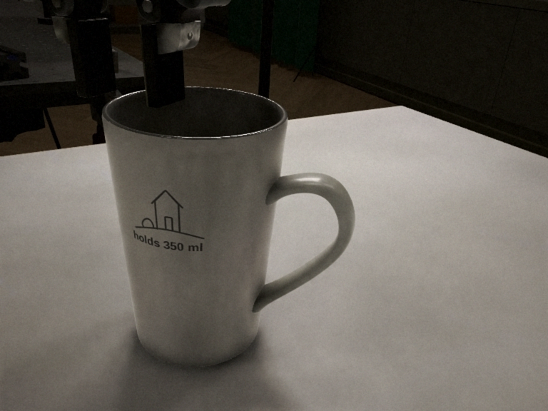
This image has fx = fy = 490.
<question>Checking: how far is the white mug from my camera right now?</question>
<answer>19.6 centimetres</answer>
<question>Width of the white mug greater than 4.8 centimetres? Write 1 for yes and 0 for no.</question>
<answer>1</answer>
